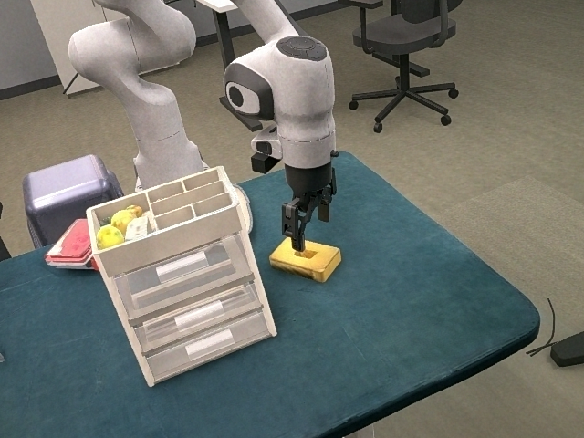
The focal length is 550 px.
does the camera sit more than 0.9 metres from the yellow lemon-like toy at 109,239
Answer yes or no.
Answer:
no
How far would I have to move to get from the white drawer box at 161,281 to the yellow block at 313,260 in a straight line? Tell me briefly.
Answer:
Roughly 0.326 metres.
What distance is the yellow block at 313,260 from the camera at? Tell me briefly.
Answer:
Somewhere near 0.985 metres.
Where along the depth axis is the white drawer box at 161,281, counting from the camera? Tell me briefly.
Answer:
The camera is 0.737 metres from the white drawer box at 161,281.
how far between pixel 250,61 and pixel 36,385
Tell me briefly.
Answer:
I get 0.597 metres.
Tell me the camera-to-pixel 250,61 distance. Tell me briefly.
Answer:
Its depth is about 0.806 metres.
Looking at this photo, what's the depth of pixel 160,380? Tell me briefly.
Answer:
That's 0.832 metres.
